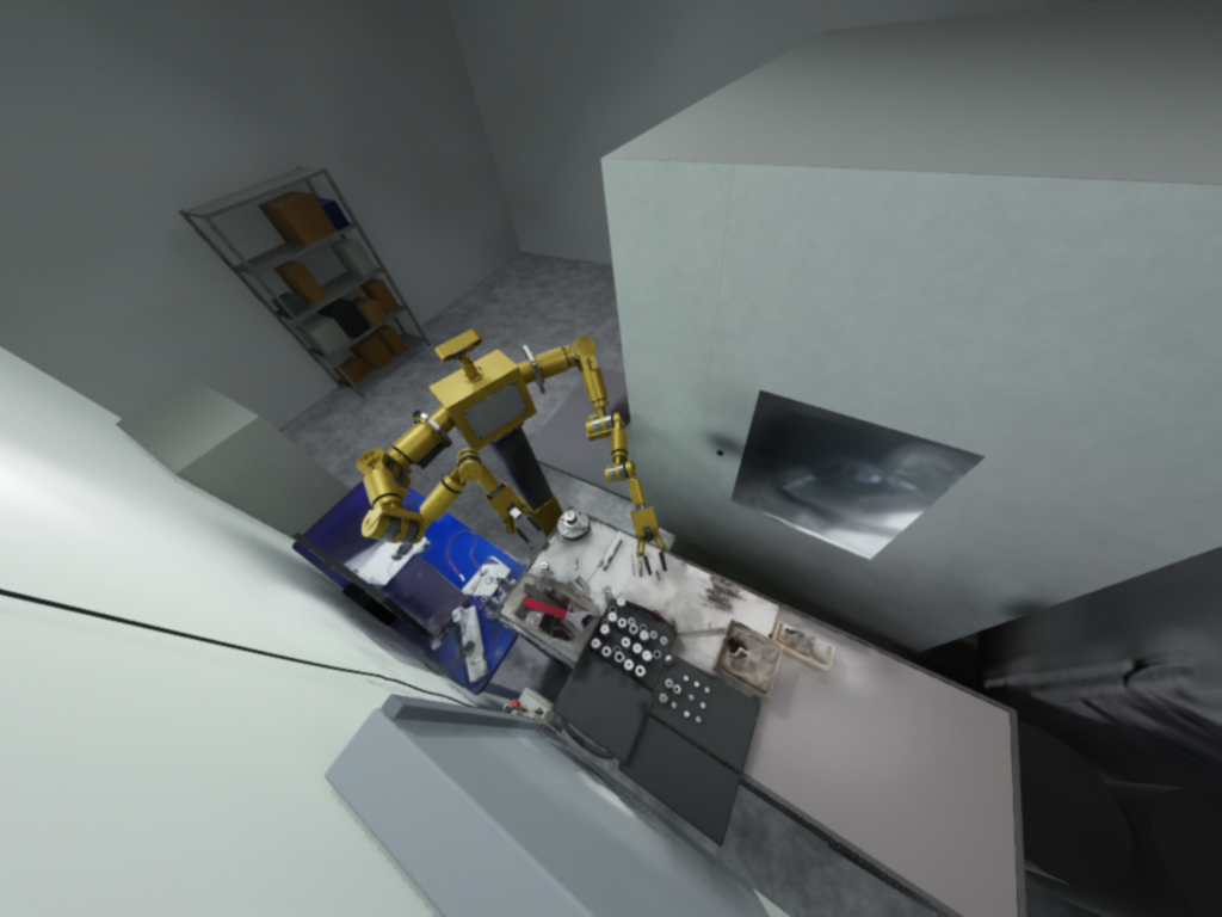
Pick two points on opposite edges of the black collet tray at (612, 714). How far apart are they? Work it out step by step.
Actual span ≈ 25.6 cm
Edge pixels: (576, 663), (652, 694)
Apparent span = √((652 - 576)² + (694 - 663)²) = 82 px
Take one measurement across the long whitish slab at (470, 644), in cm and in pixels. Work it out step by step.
Actual span ≈ 30.2 cm
Edge pixels: (463, 607), (478, 679)
Apparent span = √((478 - 463)² + (679 - 607)²) = 74 px
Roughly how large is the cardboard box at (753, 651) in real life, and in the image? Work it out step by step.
Actual span ≈ 16.6 cm
Edge pixels: (737, 683), (762, 634)
Apparent span = √((762 - 737)² + (683 - 634)²) = 55 px
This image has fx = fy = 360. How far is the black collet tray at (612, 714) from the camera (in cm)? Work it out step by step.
Depth = focal length × actual span / apparent span = 360 × 25.6 / 82 = 112.4 cm
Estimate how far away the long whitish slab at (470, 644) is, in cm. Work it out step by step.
Depth = focal length × actual span / apparent span = 360 × 30.2 / 74 = 146.9 cm
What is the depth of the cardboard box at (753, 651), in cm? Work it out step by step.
Depth = focal length × actual span / apparent span = 360 × 16.6 / 55 = 108.7 cm
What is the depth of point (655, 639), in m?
1.20
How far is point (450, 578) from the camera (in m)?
1.80
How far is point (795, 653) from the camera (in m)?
1.13
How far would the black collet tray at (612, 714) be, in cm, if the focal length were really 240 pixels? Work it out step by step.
Depth = focal length × actual span / apparent span = 240 × 25.6 / 82 = 74.9 cm
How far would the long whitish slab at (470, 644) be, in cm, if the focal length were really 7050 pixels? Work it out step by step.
Depth = focal length × actual span / apparent span = 7050 × 30.2 / 74 = 2877.2 cm
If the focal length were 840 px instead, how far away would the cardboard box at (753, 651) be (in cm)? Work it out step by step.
Depth = focal length × actual span / apparent span = 840 × 16.6 / 55 = 253.5 cm
